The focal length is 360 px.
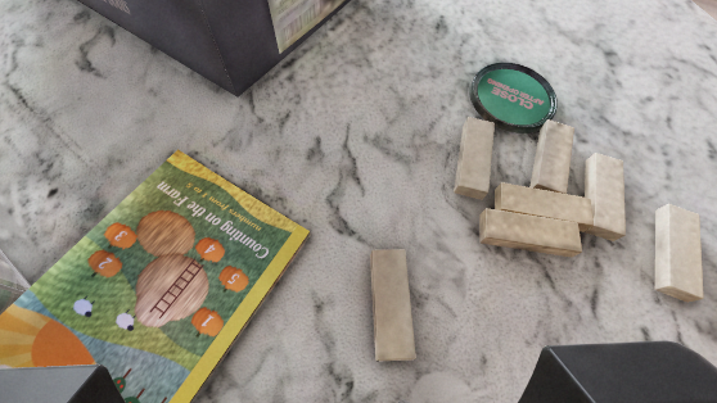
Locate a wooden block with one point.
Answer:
(391,268)

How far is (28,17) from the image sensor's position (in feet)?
1.22

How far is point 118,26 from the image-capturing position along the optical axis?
0.37 meters

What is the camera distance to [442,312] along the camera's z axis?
272mm

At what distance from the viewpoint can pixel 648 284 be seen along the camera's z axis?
0.961 ft

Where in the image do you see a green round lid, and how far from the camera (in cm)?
(531, 91), 36.8 cm

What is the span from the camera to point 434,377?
252 mm

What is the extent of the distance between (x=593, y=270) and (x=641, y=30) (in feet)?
1.07

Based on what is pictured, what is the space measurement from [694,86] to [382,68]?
0.34 meters

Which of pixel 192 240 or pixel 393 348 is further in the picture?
pixel 192 240

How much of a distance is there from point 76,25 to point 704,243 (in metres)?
0.63

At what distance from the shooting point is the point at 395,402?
0.24 metres

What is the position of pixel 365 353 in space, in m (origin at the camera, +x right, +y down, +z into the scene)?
(0.005, 0.105, 0.256)

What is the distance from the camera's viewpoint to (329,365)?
0.25m

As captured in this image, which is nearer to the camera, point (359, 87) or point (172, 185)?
point (172, 185)

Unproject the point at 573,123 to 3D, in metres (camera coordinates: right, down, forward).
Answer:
(0.212, -0.077, 0.360)

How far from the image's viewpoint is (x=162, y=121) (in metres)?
0.33

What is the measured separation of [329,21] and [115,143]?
9.79 inches

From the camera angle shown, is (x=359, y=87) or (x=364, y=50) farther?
(x=364, y=50)
